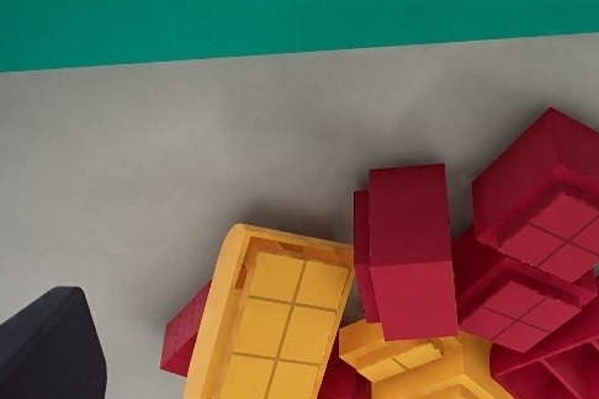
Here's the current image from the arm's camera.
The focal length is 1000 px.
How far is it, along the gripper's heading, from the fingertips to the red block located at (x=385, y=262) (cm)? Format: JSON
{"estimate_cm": 9.7}

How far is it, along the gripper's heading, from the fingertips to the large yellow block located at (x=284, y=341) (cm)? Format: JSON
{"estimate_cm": 10.3}

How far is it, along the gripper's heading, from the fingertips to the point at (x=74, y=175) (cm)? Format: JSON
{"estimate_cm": 12.5}

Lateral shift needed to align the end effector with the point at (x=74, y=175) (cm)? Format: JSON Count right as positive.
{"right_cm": -8.0}

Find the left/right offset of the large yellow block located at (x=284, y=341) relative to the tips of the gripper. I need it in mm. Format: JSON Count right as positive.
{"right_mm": -29}

